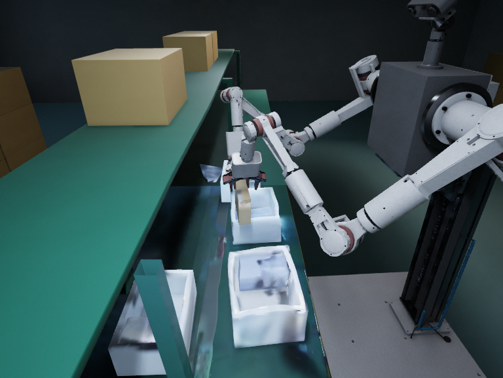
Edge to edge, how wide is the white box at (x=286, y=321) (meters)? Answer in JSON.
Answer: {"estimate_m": 0.204}
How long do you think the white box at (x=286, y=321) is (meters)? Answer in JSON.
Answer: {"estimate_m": 0.297}
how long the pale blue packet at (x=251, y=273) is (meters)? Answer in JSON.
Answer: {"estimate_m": 0.160}
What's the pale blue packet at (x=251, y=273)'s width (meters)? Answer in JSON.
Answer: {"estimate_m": 0.107}
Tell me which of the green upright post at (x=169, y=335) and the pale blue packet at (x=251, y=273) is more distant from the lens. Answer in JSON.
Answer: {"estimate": "pale blue packet"}
